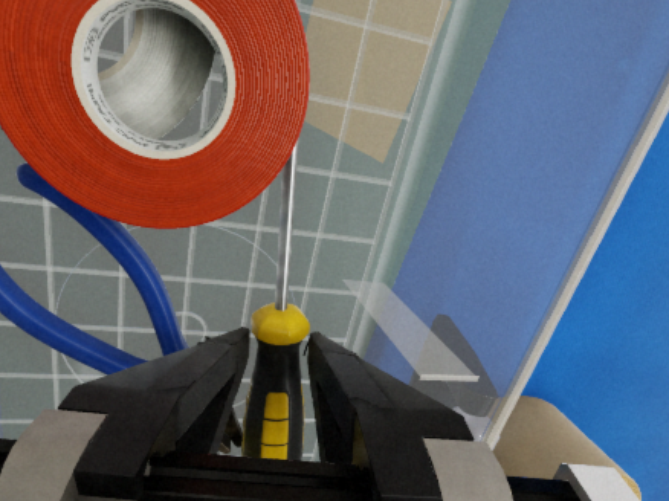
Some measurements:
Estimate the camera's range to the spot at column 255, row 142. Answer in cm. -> 10.4cm
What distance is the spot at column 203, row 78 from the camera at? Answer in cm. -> 11.1cm
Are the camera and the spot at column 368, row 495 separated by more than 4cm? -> Yes
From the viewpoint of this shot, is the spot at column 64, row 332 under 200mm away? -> Yes
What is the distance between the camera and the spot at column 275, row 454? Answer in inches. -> 6.3in
